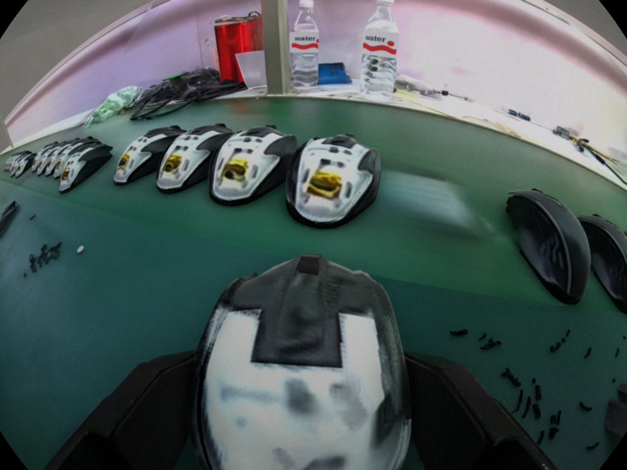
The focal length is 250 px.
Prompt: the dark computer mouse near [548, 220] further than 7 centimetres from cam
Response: yes

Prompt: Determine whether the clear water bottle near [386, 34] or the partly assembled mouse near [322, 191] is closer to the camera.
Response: the partly assembled mouse

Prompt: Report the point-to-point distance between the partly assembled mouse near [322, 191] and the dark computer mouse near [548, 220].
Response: around 17 centimetres

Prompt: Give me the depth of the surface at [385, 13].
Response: around 32 centimetres

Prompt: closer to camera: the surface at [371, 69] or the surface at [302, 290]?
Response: the surface at [302, 290]

